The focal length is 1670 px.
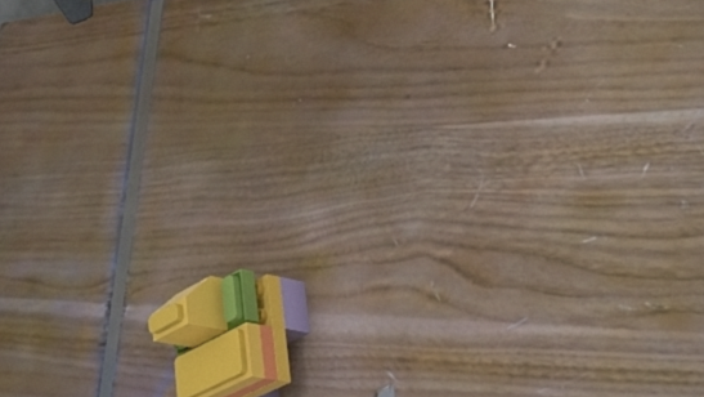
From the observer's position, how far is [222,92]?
1070 millimetres

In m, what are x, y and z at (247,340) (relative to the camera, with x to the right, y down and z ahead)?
(-0.058, 0.079, 0.926)

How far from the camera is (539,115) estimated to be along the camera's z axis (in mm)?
863

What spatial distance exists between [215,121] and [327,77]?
106 millimetres

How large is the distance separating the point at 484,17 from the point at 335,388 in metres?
0.223

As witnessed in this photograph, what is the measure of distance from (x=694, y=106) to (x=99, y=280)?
488 mm

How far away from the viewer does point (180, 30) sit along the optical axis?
1.117 m

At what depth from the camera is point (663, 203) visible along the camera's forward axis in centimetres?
79.3

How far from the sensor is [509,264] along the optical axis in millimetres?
859

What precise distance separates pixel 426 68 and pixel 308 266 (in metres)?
0.137

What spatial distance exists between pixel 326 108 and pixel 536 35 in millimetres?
164

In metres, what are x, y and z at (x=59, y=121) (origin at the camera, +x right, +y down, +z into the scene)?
(-0.211, -0.055, 1.208)

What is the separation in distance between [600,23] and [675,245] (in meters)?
0.129

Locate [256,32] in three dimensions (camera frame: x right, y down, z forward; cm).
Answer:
(-6.0, -10.5, 105.5)

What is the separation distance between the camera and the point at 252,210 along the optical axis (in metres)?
1.023

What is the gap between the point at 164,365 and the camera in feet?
3.478

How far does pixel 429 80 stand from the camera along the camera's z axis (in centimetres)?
92.9

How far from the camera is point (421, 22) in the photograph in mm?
943
